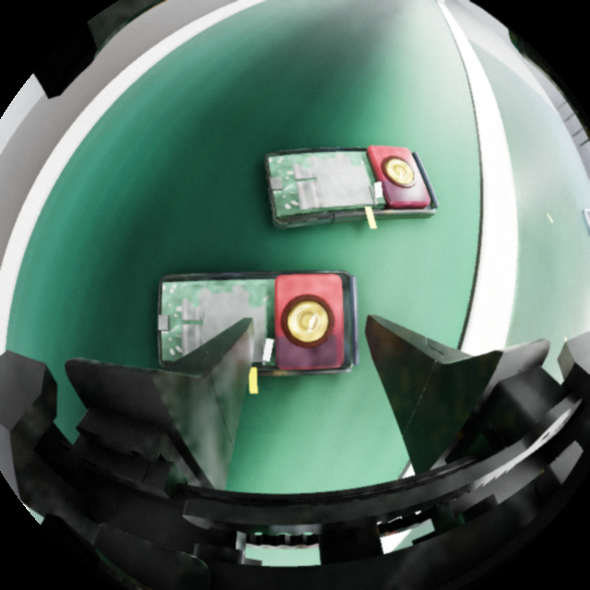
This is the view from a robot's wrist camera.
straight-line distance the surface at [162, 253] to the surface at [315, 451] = 6.2 in
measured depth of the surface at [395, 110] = 6.2 in
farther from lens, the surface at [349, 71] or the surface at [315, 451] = the surface at [349, 71]
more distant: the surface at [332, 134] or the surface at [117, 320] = the surface at [332, 134]
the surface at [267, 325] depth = 4.8 in
